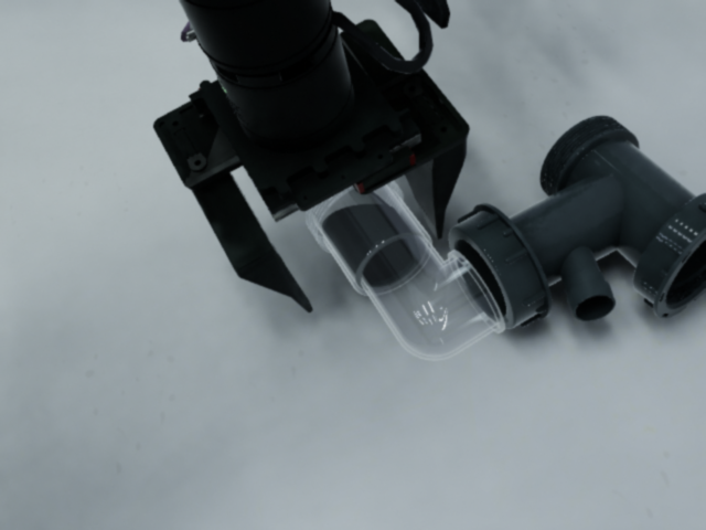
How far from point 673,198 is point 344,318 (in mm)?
187

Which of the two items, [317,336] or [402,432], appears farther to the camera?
[317,336]

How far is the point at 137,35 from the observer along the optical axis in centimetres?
65.0

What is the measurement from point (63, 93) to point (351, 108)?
13.76 inches

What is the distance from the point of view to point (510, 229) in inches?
14.90

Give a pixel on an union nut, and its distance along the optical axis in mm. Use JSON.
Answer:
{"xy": [491, 242], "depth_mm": 379}

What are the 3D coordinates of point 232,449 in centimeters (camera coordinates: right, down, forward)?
(-6.3, 9.6, 39.9)

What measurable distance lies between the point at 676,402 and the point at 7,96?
544 mm

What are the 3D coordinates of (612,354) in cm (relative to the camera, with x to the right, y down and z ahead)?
(13.7, 4.7, 40.2)

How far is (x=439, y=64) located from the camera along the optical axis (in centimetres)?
57.0

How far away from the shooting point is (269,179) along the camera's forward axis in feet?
1.159

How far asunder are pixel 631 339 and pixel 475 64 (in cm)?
25.2

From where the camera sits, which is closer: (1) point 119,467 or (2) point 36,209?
(1) point 119,467

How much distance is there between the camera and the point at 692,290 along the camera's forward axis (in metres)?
0.413

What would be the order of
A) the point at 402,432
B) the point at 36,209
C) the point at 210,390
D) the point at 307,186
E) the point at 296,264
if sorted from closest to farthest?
the point at 307,186, the point at 402,432, the point at 210,390, the point at 296,264, the point at 36,209

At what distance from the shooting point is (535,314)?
0.397 meters

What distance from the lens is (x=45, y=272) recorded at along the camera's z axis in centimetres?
49.6

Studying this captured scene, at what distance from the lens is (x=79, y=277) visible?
48.9cm
